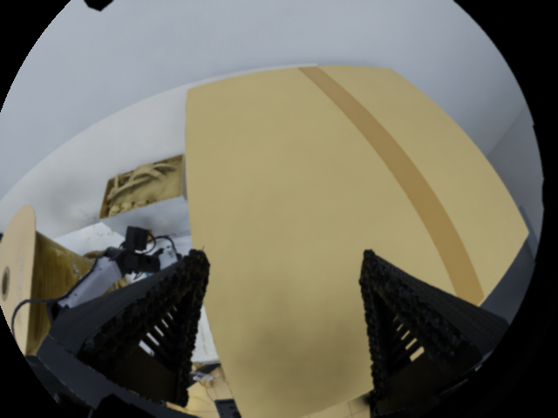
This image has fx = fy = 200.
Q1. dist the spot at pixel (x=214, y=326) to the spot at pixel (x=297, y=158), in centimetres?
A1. ~19.6 centimetres

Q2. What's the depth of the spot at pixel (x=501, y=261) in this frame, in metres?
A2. ~0.153 metres

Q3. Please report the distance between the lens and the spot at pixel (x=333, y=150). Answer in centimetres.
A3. ~23.9 centimetres

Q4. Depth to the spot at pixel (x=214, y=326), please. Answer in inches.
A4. ~5.7 inches

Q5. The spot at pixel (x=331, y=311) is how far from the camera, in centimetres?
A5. ~15.2 centimetres

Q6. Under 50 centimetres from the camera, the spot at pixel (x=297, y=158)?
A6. yes

